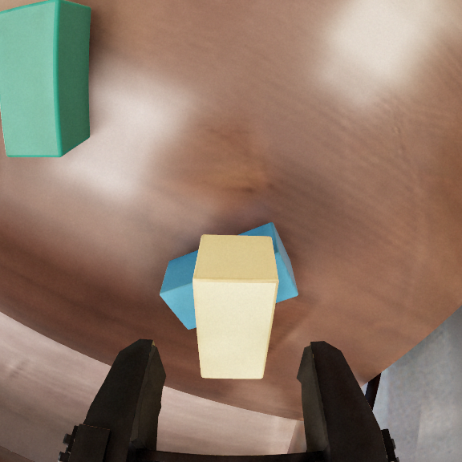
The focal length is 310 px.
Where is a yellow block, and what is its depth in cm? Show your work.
Location: (221, 265)
Opposite edges: (194, 306), (274, 308)
Span in pixels = √((274 − 194)² + (308 − 306)²) = 80 px
Actual span ≈ 2.8 cm
Depth = focal length × actual span / span in pixels = 310 × 2.8 / 80 = 10.8 cm
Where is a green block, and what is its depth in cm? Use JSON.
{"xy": [49, 119], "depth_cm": 9.3}
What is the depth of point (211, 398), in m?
0.242
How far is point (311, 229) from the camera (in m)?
0.154
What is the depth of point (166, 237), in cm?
15.5
